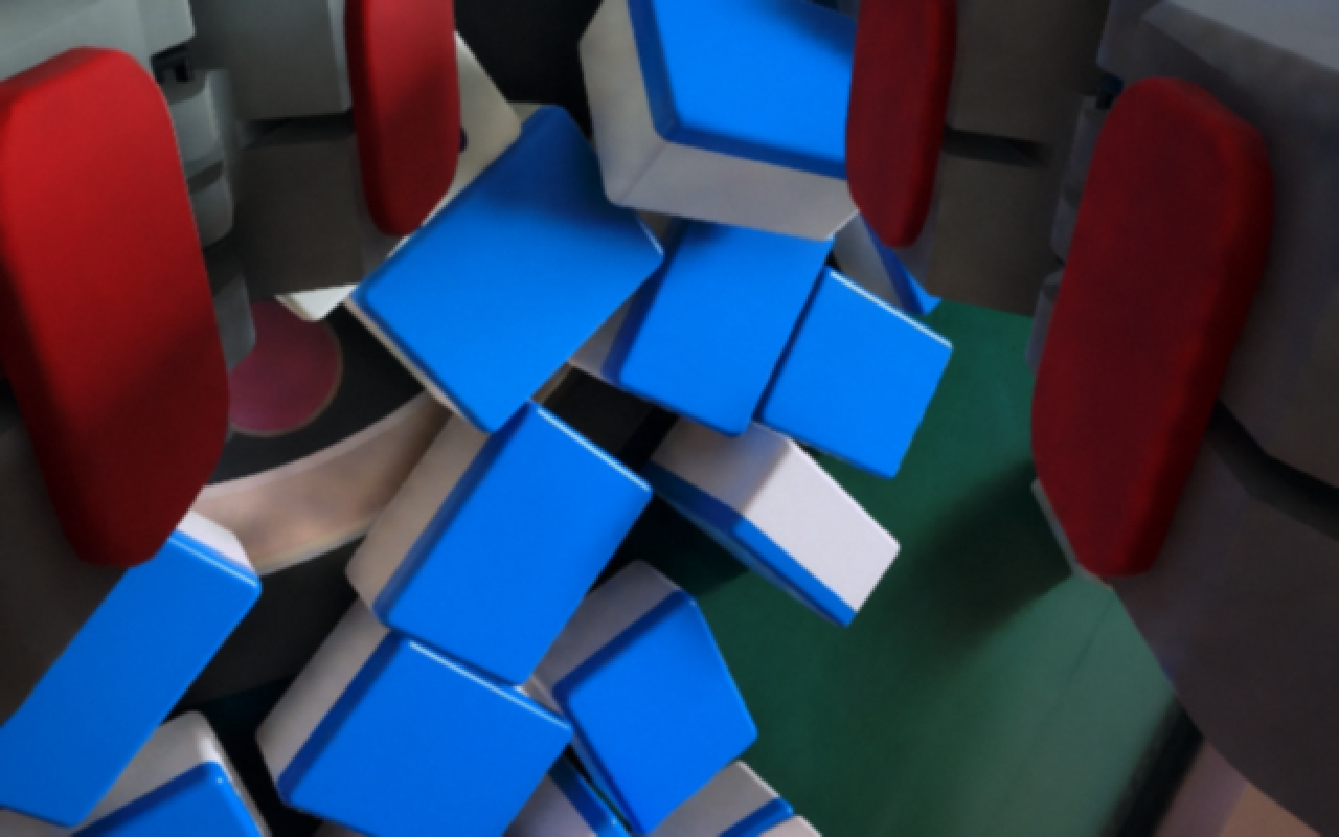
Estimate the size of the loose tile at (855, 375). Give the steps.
Actual size ≈ 3.4 cm
Edges: (820, 451), (889, 305)
Apparent size = √((889 - 820)² + (451 - 305)²) = 161 px
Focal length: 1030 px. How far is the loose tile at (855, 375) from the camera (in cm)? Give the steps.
Depth = focal length × actual size / apparent size = 1030 × 3.4 / 161 = 21.8 cm
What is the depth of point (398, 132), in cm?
11.1
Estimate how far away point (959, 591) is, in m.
0.292
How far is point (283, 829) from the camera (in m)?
0.197
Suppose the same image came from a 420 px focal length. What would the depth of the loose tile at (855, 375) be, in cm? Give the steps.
Depth = focal length × actual size / apparent size = 420 × 3.4 / 161 = 8.9 cm
